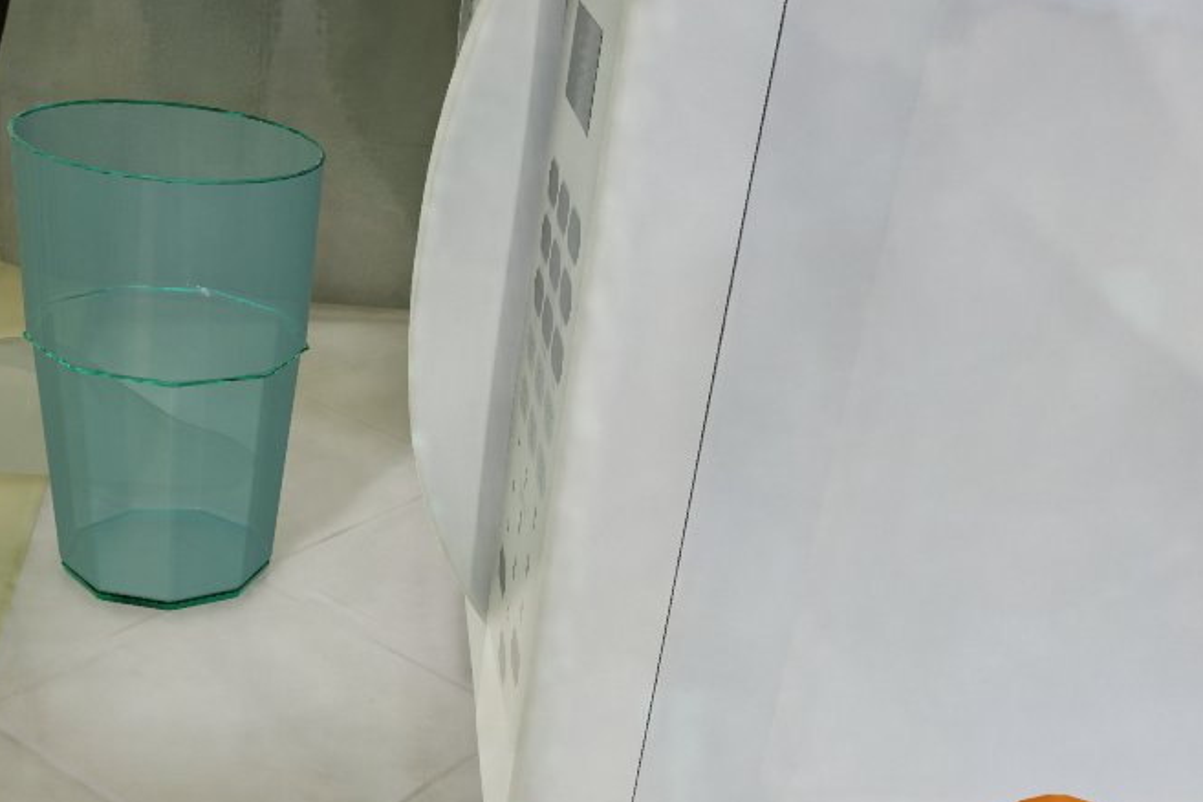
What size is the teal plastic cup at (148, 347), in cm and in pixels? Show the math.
Real span ≈ 15.8 cm
Edge pixels: (126, 603), (170, 102)
Span in pixels = √((170 - 126)² + (603 - 102)²) = 503 px
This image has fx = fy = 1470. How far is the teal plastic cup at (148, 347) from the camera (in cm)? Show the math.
Depth = focal length · real span / span in pixels = 1470 · 15.8 / 503 = 46.2 cm
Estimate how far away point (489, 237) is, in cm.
33.9
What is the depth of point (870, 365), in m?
0.282
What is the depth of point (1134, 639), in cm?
32.5
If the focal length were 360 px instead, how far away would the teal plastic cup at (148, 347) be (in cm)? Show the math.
Depth = focal length · real span / span in pixels = 360 · 15.8 / 503 = 11.3 cm
